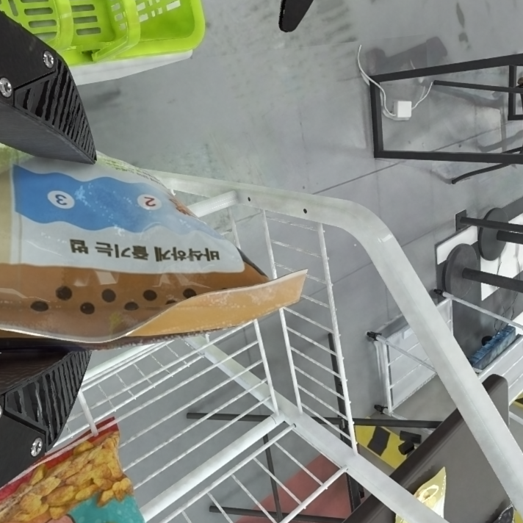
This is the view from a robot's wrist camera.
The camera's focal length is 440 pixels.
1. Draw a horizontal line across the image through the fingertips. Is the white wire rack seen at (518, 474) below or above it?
The white wire rack seen at (518, 474) appears below the fingertips in the image.
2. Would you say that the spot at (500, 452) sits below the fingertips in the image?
Yes.
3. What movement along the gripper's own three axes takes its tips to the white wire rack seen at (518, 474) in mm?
Move 215 millimetres to the right, 128 millimetres down and 78 millimetres forward.
